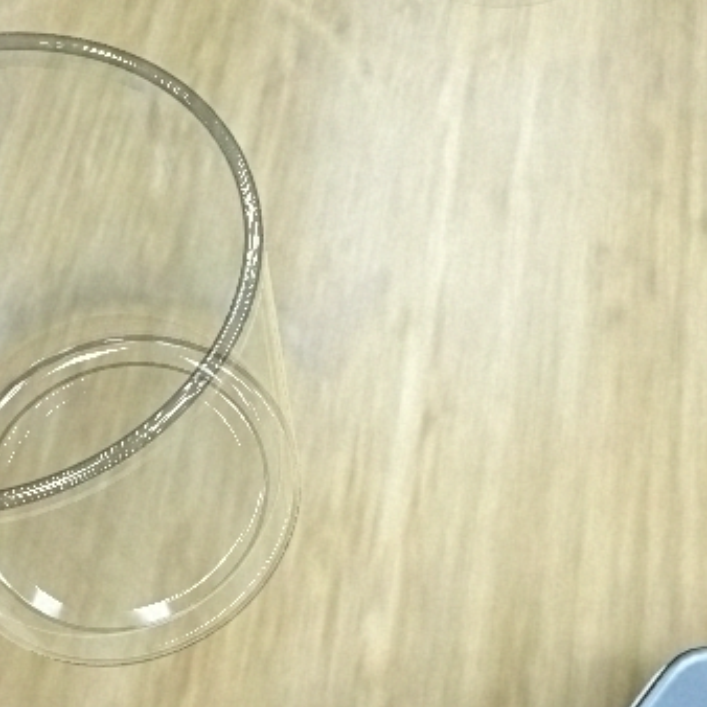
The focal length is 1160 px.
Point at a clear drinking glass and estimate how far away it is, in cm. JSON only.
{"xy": [84, 254], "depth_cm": 25.1}
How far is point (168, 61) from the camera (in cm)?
32.3
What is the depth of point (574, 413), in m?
0.277
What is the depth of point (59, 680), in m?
0.249
